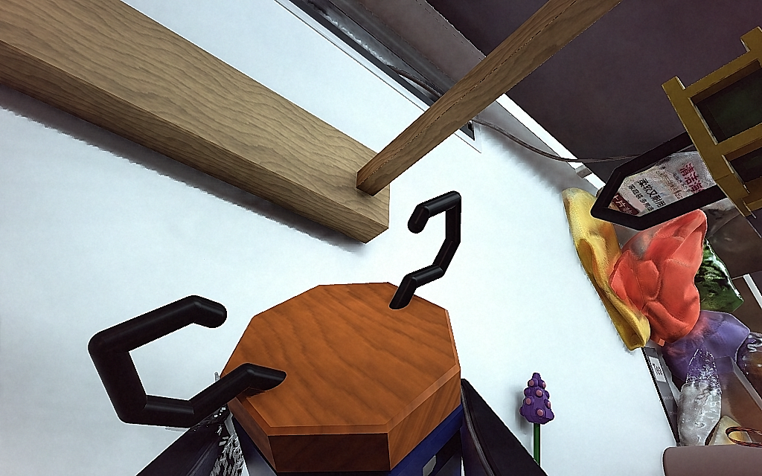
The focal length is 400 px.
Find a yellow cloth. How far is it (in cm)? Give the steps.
Location: (594, 243)
Edges: (576, 188), (635, 348)
Apparent size = √((635 - 576)² + (348 - 188)²) = 171 px
True size ≈ 25.6 cm
Depth = focal length · true size / apparent size = 400 · 25.6 / 171 = 59.9 cm
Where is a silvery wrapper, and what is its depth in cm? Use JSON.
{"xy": [705, 390], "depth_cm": 55.3}
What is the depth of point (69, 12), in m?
0.21
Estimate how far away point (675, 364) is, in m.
0.60
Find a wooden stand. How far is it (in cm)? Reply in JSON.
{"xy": [345, 191], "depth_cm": 28.3}
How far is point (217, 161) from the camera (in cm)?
24.2
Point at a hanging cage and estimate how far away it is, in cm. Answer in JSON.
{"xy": [731, 187], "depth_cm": 9.9}
